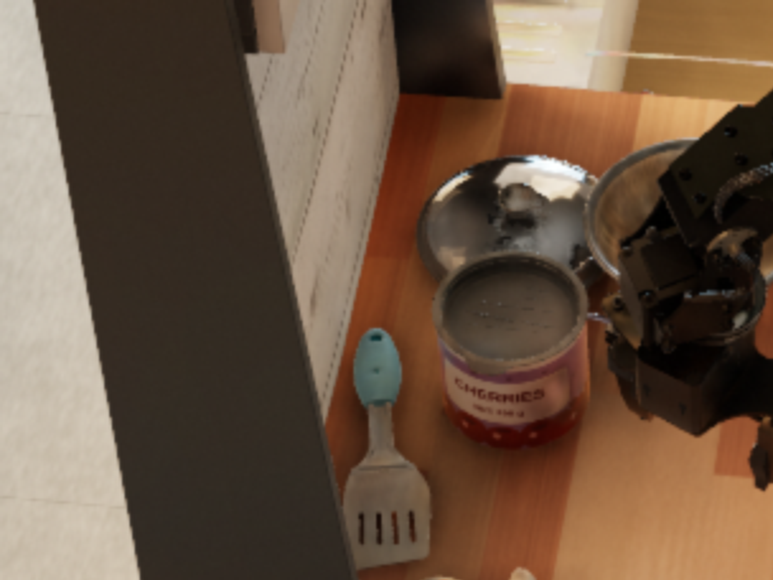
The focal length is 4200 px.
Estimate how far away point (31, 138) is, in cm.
261.1
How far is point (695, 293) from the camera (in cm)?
156.5
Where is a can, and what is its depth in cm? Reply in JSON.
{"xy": [542, 395], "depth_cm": 173.0}
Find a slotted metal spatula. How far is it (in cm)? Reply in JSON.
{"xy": [382, 487], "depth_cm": 172.2}
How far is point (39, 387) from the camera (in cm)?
247.9
